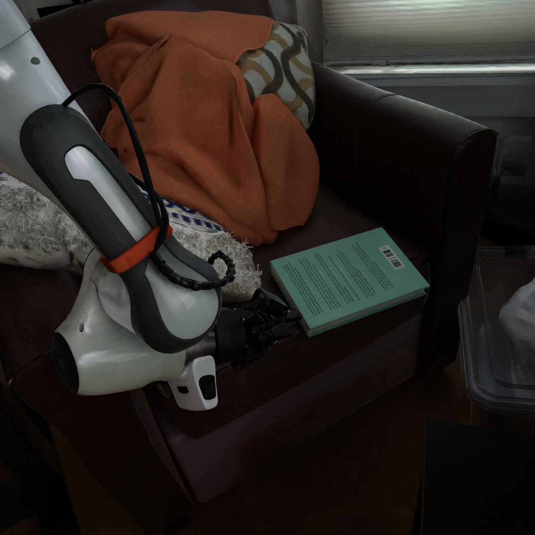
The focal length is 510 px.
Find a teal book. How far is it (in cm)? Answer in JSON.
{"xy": [353, 288], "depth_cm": 87.3}
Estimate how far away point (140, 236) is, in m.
0.45
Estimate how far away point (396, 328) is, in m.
1.07
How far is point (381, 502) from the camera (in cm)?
108.6
